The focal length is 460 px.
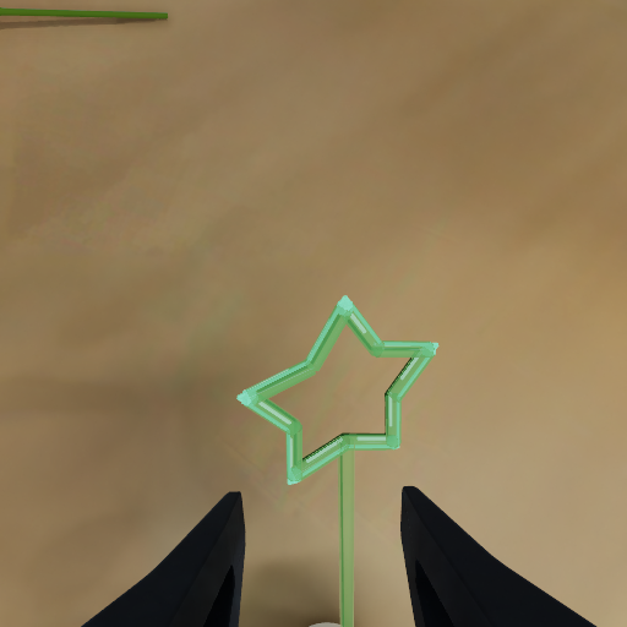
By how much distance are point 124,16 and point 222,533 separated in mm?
368

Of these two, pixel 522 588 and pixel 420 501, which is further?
pixel 420 501

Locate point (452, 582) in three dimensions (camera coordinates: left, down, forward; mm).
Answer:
(-21, 40, 68)

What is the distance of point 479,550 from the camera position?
72 mm

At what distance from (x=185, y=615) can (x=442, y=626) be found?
5.0cm

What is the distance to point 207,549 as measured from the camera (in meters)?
0.075

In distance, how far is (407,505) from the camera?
97mm

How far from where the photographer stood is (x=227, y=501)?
9.5 cm

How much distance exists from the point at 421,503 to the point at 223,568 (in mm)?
39

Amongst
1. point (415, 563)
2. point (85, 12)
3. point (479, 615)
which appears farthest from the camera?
point (85, 12)

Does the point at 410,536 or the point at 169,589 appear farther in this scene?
the point at 410,536

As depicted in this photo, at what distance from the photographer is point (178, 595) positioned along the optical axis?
0.062 m

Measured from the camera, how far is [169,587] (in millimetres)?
64

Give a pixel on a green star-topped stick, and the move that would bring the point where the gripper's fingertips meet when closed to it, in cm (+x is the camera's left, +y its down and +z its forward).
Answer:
(339,447), offset (-0.4, -1.5, 0.0)

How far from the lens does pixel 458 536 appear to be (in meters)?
0.076

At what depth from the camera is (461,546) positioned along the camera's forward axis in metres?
0.073

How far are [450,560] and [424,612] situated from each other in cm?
2.5

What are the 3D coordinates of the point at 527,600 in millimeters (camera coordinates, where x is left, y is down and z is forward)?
(-27, 37, 59)
